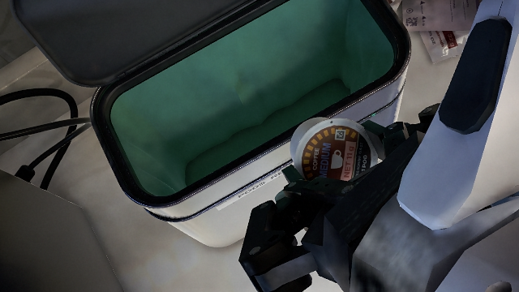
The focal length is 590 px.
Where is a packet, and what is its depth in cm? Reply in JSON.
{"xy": [435, 45], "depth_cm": 65.5}
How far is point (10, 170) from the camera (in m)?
0.691
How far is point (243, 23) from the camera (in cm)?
47.8
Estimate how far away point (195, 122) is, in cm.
56.9
